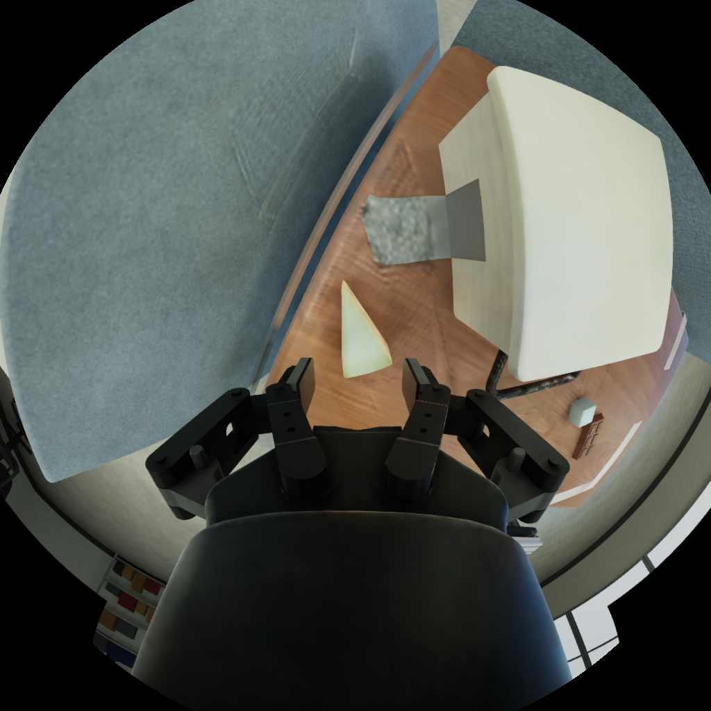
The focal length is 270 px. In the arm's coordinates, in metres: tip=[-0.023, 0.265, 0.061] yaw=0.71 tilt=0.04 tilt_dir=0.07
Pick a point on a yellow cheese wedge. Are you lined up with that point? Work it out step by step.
Yellow cheese wedge: pixel (358, 343)
Going straight down, the gripper lands at: (357, 362)
Offset right in the image ≈ 0.001 m
Offset up in the image ≈ 0.014 m
Image right, in the arm's axes = (cos(yaw), sin(yaw)) = (cos(0.71), sin(0.71)) = (0.758, 0.652)
Image up, in the arm's axes = (-sin(yaw), cos(yaw)) = (-0.652, 0.758)
Move = offset right * image right + offset up * image up = 0.001 * (0.758, 0.652) + 0.014 * (-0.652, 0.758) = (-0.008, 0.011) m
Goal = tip + move = (-0.023, 0.265) + (-0.008, 0.011) = (-0.031, 0.276) m
Length of the move = sqrt((-0.008)^2 + 0.011^2) = 0.014 m
Lined up (within 0.02 m)? 0.014 < 0.02, so yes
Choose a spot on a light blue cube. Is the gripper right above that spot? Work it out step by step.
Light blue cube: pixel (584, 406)
Going straight down, the gripper lands at: (357, 362)
Offset right in the image ≈ 0.253 m
Offset up in the image ≈ -0.065 m
Image right, in the arm's axes = (cos(yaw), sin(yaw)) = (cos(0.71), sin(0.71)) = (0.758, 0.652)
Image up, in the arm's axes = (-sin(yaw), cos(yaw)) = (-0.652, 0.758)
Move = offset right * image right + offset up * image up = 0.253 * (0.758, 0.652) + (-0.065) * (-0.652, 0.758) = (0.234, 0.116) m
Goal = tip + move = (-0.023, 0.265) + (0.234, 0.116) = (0.211, 0.381) m
Length of the move = sqrt(0.234^2 + 0.116^2) = 0.261 m
Lined up (within 0.02 m)? 0.261 >= 0.02, so no
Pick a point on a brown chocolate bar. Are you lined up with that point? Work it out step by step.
Brown chocolate bar: pixel (591, 433)
Going straight down, the gripper lands at: (357, 362)
Offset right in the image ≈ 0.302 m
Offset up in the image ≈ -0.113 m
Image right, in the arm's axes = (cos(yaw), sin(yaw)) = (cos(0.71), sin(0.71)) = (0.758, 0.652)
Image up, in the arm's axes = (-sin(yaw), cos(yaw)) = (-0.652, 0.758)
Move = offset right * image right + offset up * image up = 0.302 * (0.758, 0.652) + (-0.113) * (-0.652, 0.758) = (0.303, 0.111) m
Goal = tip + move = (-0.023, 0.265) + (0.303, 0.111) = (0.280, 0.376) m
Length of the move = sqrt(0.303^2 + 0.111^2) = 0.323 m
Lined up (within 0.02 m)? 0.323 >= 0.02, so no
